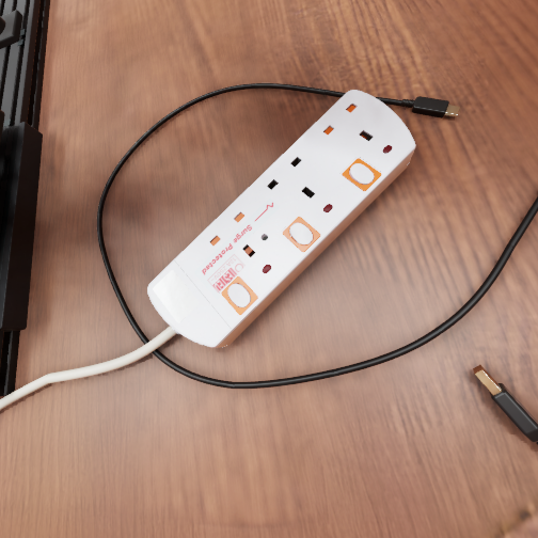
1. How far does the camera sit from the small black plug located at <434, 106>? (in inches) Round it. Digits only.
8
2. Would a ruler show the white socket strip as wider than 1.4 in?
yep
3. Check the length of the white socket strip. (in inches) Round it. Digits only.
8
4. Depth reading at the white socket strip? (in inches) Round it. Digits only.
7
